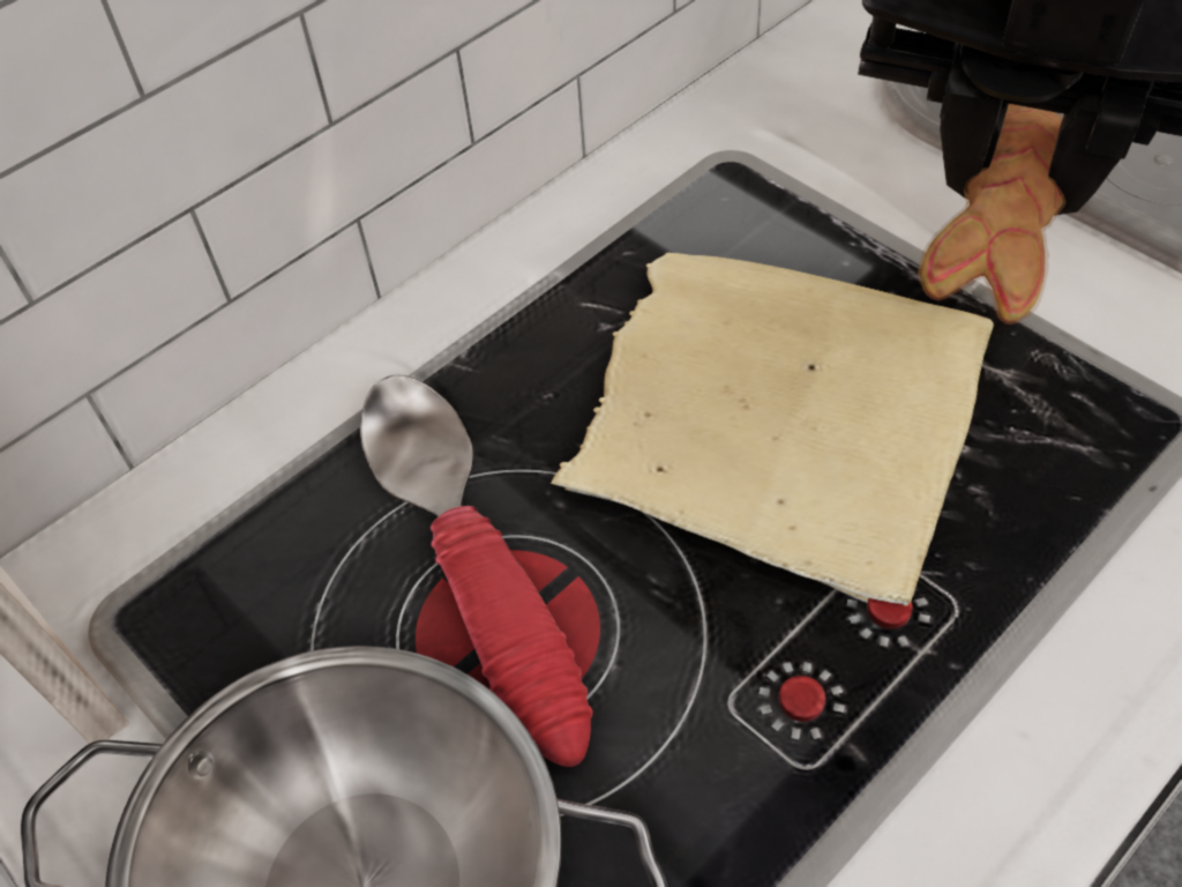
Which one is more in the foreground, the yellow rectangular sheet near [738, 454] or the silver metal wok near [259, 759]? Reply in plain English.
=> The silver metal wok is nearer.
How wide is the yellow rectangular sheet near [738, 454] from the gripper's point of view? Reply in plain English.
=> Best guess: 10.8 cm.
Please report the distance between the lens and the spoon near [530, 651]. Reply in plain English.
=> It's about 31.0 cm away.
